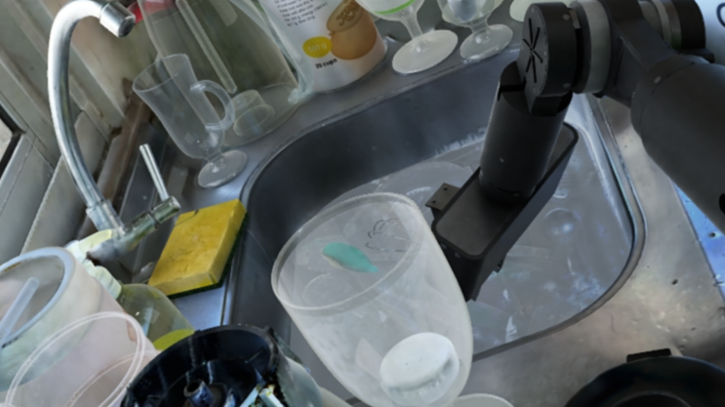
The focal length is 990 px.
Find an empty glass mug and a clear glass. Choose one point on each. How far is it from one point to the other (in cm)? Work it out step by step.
Empty glass mug: at (176, 71), depth ≈ 102.5 cm
Clear glass: at (388, 345), depth ≈ 53.1 cm
Gap across the image ≈ 35.3 cm
Depth gap = 102.5 - 53.1 = 49.4 cm
Distance = √(gap across the image² + depth gap²) = √(35.3² + 49.4²) = 60.7 cm
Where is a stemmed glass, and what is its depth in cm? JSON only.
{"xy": [469, 15], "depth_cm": 99.0}
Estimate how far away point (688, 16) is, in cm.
59.4
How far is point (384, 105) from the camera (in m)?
1.047
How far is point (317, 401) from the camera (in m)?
0.455
